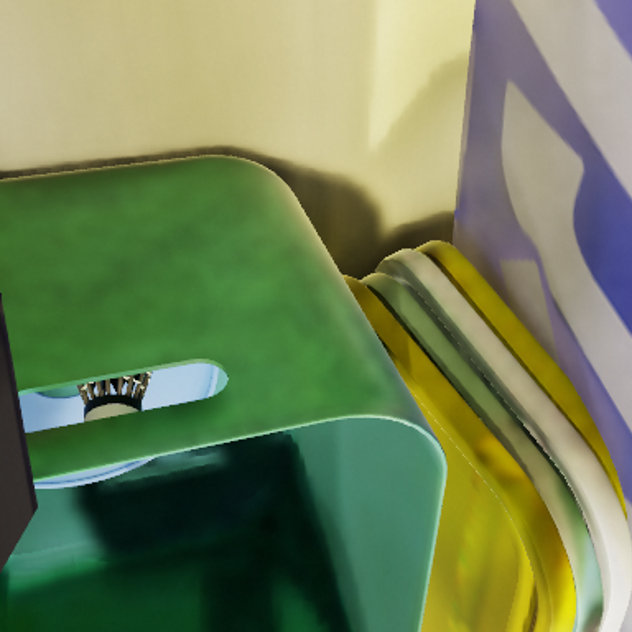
<question>With 0.7m more along my pointing direction, would I still be short of the stacked bin lids at <483, 303>?
1. No 2. Yes</question>
<answer>1</answer>
<question>Where does the surface at <627, 387> sit relative to the end effector, in its frame, along all three axes?
1. right: 0.101m, up: 0.127m and forward: 0.267m 2. right: 0.101m, down: 0.127m and forward: 0.267m 3. left: 0.101m, up: 0.127m and forward: 0.267m 4. left: 0.101m, down: 0.127m and forward: 0.267m</question>
<answer>2</answer>
<question>How deep is the surface at <71, 461> relative to the fingertips, in the gripper's pointing direction?
1. 0.370m 2. 0.705m 3. 0.194m</question>
<answer>3</answer>
<question>How far left or right should I steer the arm to line up with the stacked bin lids at <483, 303>?
1. left: 0.055m 2. right: 0.055m</question>
<answer>2</answer>
<question>how much sideways and how much vertical for the gripper to target the surface at <71, 461>
1. left: 0.095m and down: 0.114m 2. left: 0.095m and up: 0.114m 3. right: 0.095m and down: 0.114m 4. right: 0.095m and up: 0.114m</question>
<answer>1</answer>
